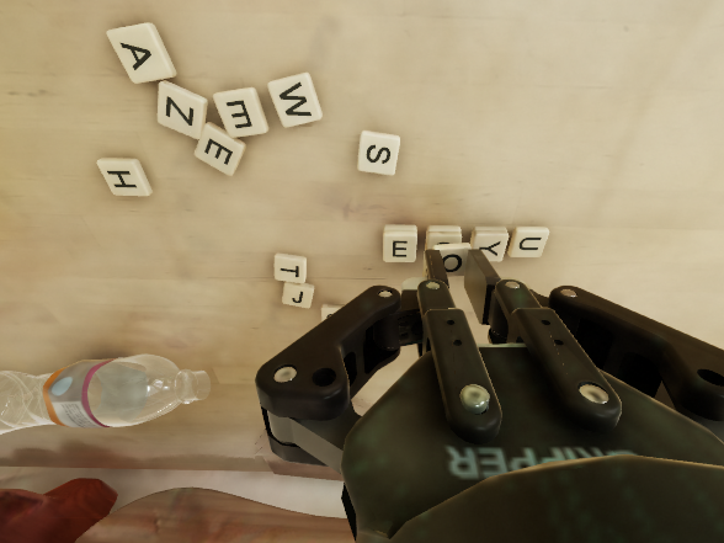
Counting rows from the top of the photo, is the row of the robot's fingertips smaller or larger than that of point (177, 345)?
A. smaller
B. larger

A. smaller

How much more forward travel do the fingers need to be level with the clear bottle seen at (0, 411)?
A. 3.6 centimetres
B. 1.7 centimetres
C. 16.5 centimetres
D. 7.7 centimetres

B. 1.7 centimetres

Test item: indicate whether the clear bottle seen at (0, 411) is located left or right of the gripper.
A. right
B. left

B. left

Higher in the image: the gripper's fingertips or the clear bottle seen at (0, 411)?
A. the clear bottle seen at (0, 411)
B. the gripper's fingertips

B. the gripper's fingertips

